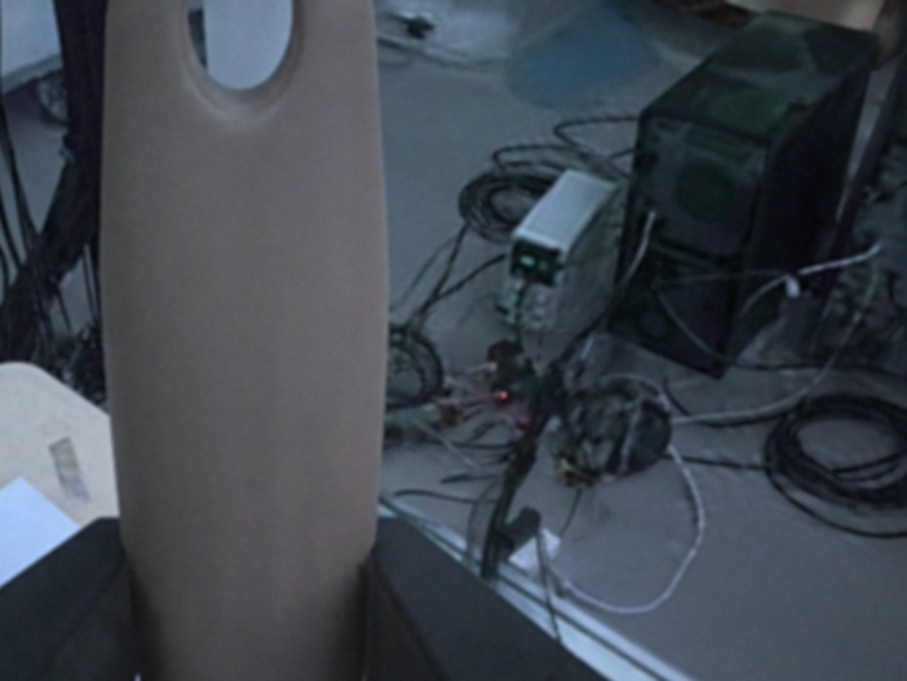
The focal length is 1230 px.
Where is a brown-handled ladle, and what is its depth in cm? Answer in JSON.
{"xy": [242, 322], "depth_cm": 9.6}
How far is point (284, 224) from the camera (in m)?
0.094
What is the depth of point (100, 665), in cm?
9.9
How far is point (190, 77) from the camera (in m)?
0.091
